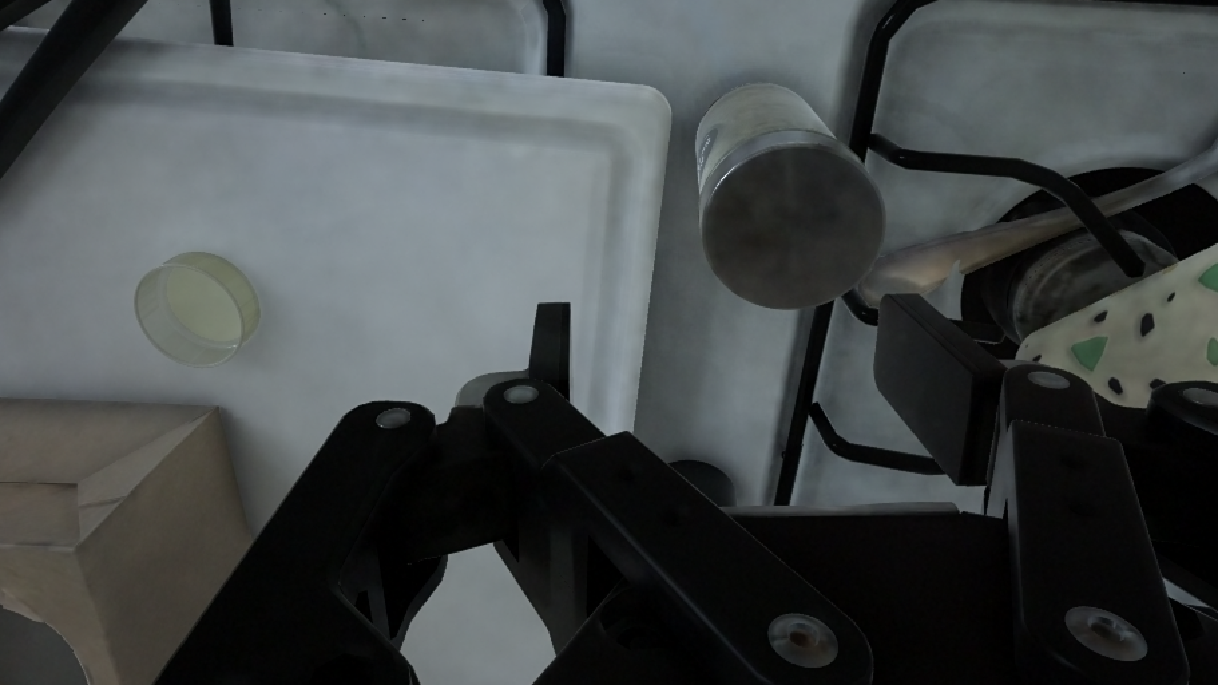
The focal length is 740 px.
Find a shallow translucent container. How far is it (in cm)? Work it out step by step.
Location: (211, 297)
Edge pixels: (155, 266), (239, 350)
Span in the image = √((239 - 155)² + (350 - 266)²) = 119 px
Real span ≈ 4.1 cm
Depth = focal length · real span / span in the image = 740 · 4.1 / 119 = 25.5 cm
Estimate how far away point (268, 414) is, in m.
0.29
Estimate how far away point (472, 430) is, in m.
0.11
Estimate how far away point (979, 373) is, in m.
0.12
